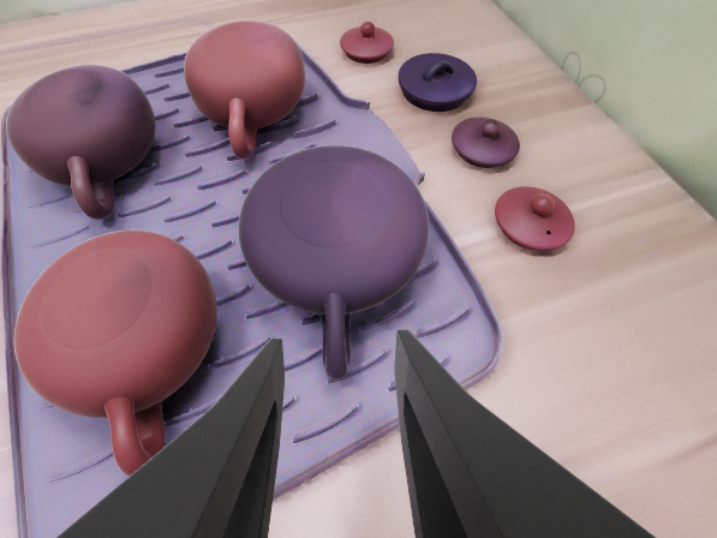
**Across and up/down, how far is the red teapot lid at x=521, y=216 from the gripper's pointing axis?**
right by 0.11 metres / down by 0.03 metres

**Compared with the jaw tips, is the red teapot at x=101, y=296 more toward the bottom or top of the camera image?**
top

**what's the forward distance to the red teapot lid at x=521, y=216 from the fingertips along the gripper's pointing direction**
0.14 metres

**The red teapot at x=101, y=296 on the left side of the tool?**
yes

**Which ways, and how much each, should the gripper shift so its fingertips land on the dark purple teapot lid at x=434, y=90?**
right by 0.07 metres / up by 0.02 metres / forward by 0.24 metres

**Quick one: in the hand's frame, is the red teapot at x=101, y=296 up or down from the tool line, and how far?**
down by 0.03 metres

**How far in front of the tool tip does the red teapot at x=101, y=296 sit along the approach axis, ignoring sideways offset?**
0.06 metres

